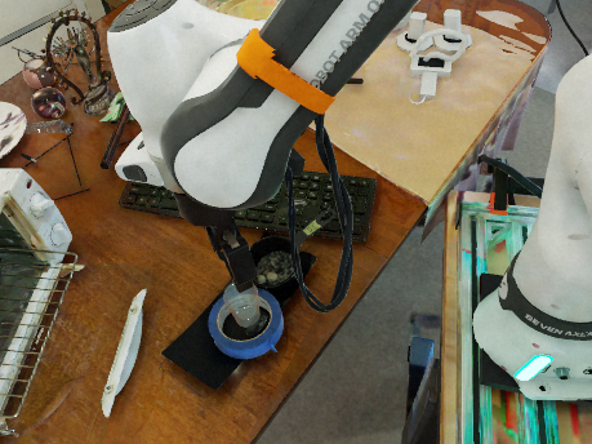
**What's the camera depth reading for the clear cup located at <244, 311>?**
68.9 cm

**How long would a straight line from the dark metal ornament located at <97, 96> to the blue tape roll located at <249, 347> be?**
69.0 cm

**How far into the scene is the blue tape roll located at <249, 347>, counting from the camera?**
67.8 cm

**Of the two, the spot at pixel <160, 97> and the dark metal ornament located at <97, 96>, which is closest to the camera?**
the spot at pixel <160, 97>

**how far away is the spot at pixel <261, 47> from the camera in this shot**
29.5 cm

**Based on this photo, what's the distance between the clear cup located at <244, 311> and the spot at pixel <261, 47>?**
45.9 cm

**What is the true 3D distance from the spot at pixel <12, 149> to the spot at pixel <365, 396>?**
112.5 cm

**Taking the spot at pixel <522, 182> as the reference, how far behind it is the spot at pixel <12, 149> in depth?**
19.1 cm

